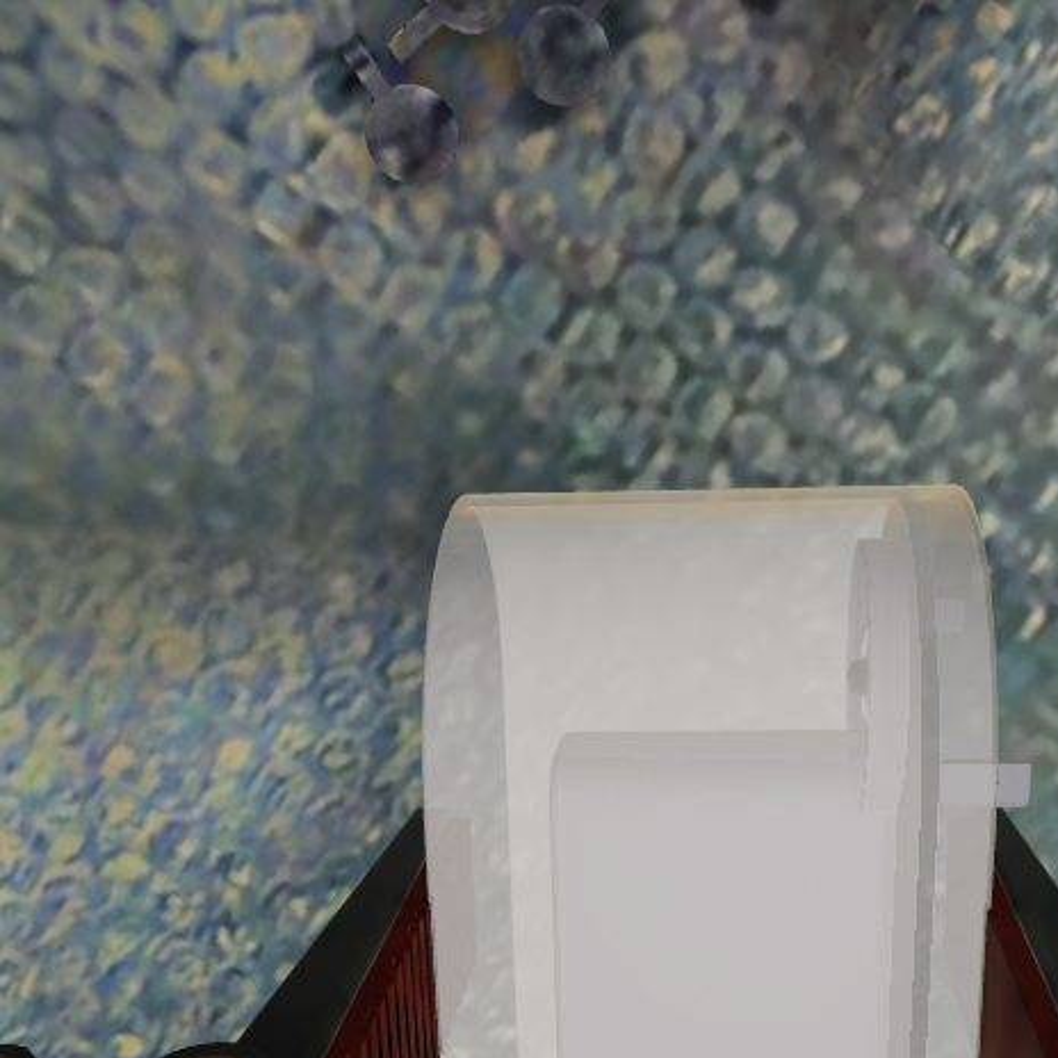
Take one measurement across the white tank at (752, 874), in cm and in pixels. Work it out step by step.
Physical span ≈ 6.6 cm
Opposite edges: (426, 874), (991, 874)
Apparent span = 991 − 426 = 565 px
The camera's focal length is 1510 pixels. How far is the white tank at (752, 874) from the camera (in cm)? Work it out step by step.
Distance = focal length × physical span ÷ apparent span = 1510 × 6.6 ÷ 565 = 17.6 cm
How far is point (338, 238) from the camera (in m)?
0.262
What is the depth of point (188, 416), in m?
0.270
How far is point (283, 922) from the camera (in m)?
0.299
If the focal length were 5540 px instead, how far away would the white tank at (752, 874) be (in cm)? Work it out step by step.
Distance = focal length × physical span ÷ apparent span = 5540 × 6.6 ÷ 565 = 64.7 cm
